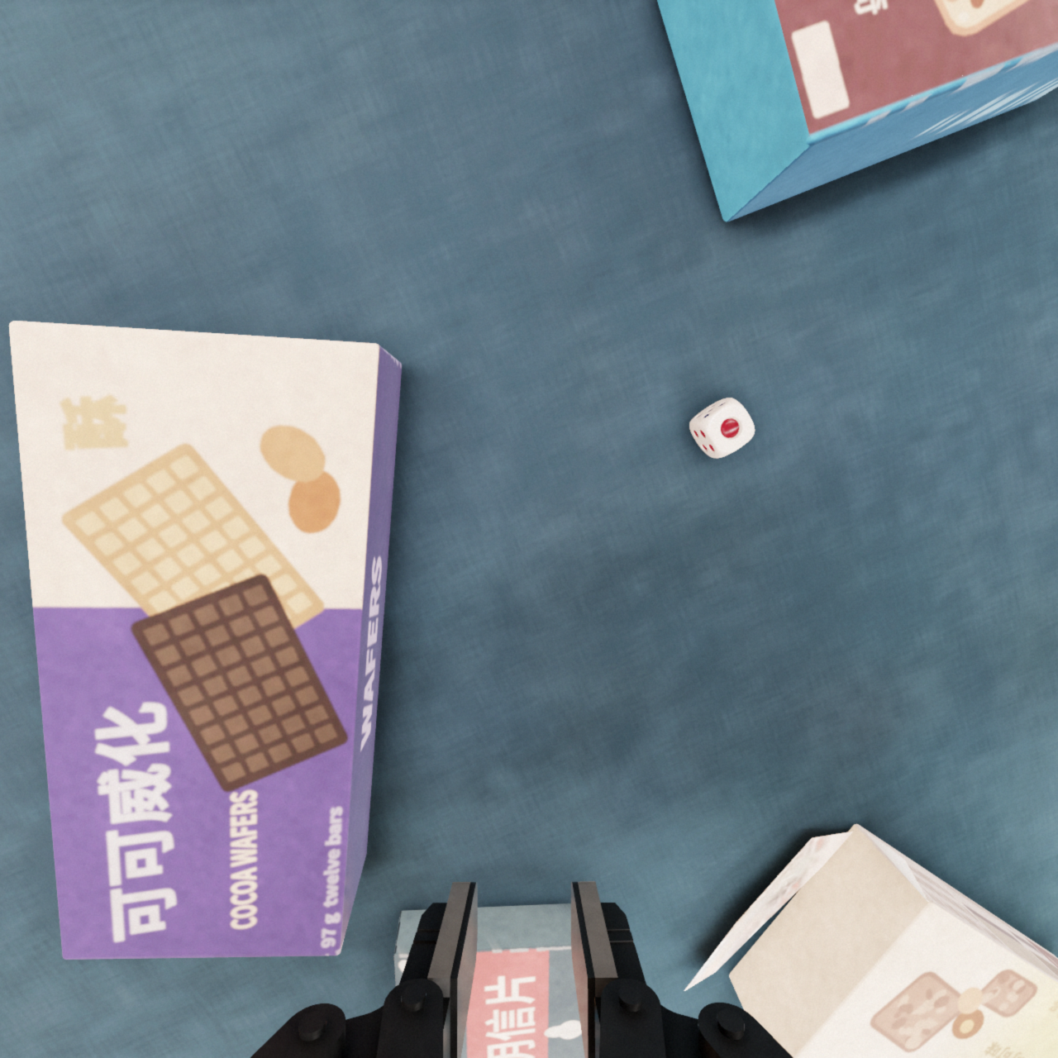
> Tell me if the white die at 731,418 would slide into a 50 mm opening without touching the sides. Answer yes or no.
yes
